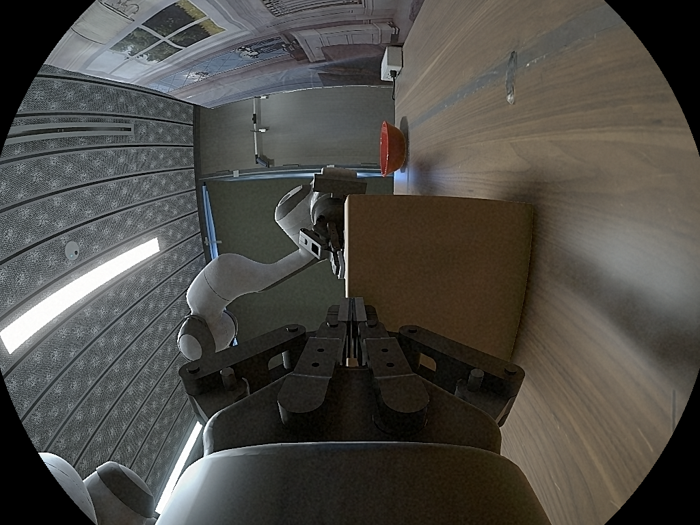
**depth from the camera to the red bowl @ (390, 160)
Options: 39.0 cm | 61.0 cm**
61.0 cm

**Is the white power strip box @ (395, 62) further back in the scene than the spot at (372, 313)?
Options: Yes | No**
Yes

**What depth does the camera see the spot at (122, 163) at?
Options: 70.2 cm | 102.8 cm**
102.8 cm

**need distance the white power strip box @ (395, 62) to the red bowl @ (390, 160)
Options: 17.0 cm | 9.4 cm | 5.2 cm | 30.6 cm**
30.6 cm

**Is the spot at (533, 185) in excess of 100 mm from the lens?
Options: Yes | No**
Yes

